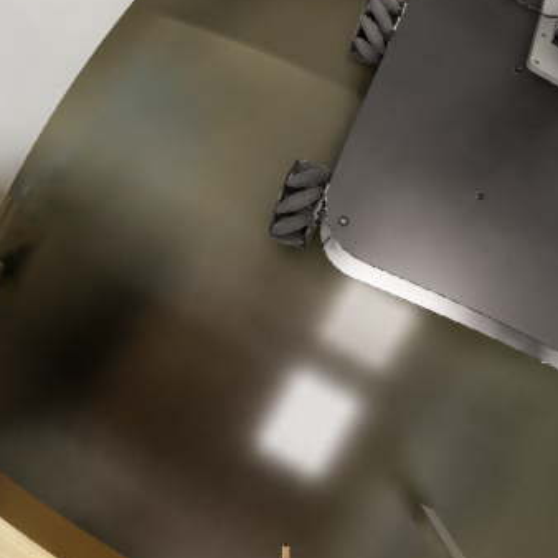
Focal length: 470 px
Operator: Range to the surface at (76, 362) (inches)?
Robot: 35 inches
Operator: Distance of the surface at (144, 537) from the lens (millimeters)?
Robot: 845 millimeters
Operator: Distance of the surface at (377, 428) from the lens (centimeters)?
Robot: 84 centimeters
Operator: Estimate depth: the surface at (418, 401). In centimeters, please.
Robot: 84 centimeters
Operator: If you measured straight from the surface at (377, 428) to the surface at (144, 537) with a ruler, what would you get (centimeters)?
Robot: 54 centimeters
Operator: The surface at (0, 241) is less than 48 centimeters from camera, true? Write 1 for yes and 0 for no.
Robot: 0
